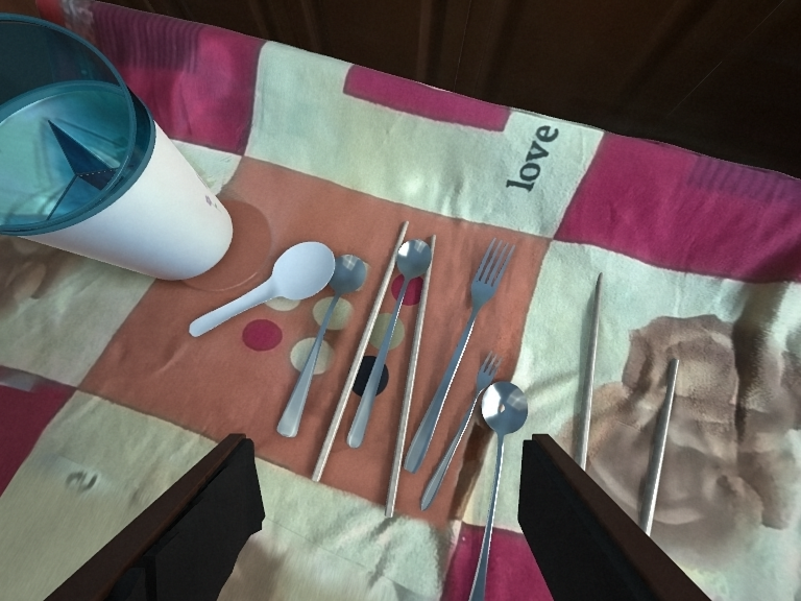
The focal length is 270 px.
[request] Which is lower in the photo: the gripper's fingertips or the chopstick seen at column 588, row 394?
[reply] The gripper's fingertips
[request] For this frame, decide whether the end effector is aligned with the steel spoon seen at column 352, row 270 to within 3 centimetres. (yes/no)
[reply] No
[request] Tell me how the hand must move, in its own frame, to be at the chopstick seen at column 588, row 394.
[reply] 16.6 centimetres to the right, 5.4 centimetres down, 15.0 centimetres forward
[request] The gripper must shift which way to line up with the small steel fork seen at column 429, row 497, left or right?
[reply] Right
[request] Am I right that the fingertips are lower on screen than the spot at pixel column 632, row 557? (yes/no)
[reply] No
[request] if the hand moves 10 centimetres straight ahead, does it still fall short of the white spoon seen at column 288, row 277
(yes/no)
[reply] Yes
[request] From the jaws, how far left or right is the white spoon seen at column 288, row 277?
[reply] 10.8 centimetres to the left
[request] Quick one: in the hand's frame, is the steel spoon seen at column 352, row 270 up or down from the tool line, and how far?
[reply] 5.1 centimetres up
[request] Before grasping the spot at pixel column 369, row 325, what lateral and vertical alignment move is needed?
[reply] 2.5 centimetres to the left, 0.1 centimetres up
